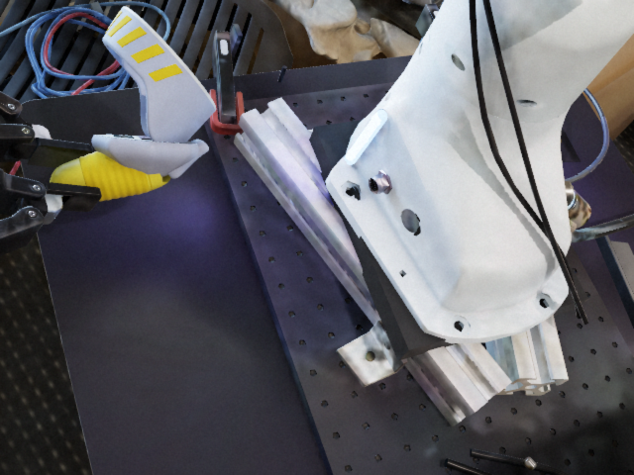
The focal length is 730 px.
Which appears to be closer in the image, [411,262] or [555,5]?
[555,5]

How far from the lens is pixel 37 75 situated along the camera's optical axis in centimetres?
99.0

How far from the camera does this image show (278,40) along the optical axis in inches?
43.84

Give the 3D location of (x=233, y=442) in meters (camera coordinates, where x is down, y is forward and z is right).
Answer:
(0.152, 0.537, -0.062)

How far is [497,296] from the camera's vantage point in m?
0.533

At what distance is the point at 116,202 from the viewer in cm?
60.9

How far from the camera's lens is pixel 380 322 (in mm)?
573

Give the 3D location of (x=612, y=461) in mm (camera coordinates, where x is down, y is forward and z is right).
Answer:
(184, 596, 242)

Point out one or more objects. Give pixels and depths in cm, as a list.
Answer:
- cable [605, 142]: 70.6 cm
- white ringed gadget [146, 165]: 46.4 cm

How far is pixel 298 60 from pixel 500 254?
82.0 centimetres

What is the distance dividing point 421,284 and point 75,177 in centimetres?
25.9

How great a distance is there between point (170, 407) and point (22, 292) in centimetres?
81.5

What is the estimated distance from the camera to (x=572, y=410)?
0.609 meters

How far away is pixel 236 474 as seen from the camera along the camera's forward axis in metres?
0.527

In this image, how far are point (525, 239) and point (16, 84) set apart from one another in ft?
2.491

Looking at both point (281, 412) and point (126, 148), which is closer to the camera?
point (126, 148)

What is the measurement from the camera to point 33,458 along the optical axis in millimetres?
1135

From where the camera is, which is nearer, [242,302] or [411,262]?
[411,262]
